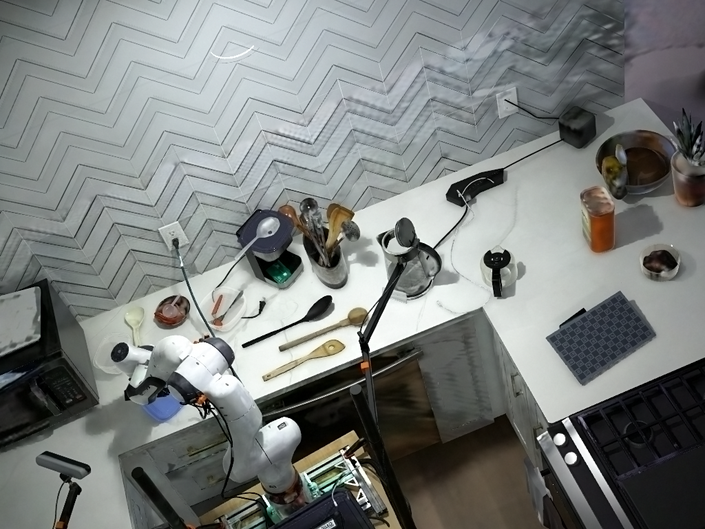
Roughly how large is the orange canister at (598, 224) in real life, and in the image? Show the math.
Physical span ≈ 23.7 cm
Edge pixels: (596, 186), (600, 252)
Apparent span = √((600 - 596)² + (252 - 186)²) = 66 px
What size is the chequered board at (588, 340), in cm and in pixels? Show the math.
Physical span ≈ 30.2 cm
Edge pixels: (561, 359), (636, 310)
Apparent span = √((636 - 561)² + (359 - 310)²) = 90 px
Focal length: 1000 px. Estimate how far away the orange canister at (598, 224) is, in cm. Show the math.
Depth = focal length · physical span / apparent span = 1000 · 23.7 / 66 = 359.1 cm
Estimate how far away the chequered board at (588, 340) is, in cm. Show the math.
Depth = focal length · physical span / apparent span = 1000 · 30.2 / 90 = 335.6 cm
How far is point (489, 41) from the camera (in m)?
3.445
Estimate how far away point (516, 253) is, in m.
3.542
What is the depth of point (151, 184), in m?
3.415
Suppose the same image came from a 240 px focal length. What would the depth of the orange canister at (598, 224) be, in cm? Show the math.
Depth = focal length · physical span / apparent span = 240 · 23.7 / 66 = 86.2 cm
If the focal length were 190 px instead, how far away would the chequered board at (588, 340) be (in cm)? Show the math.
Depth = focal length · physical span / apparent span = 190 · 30.2 / 90 = 63.8 cm
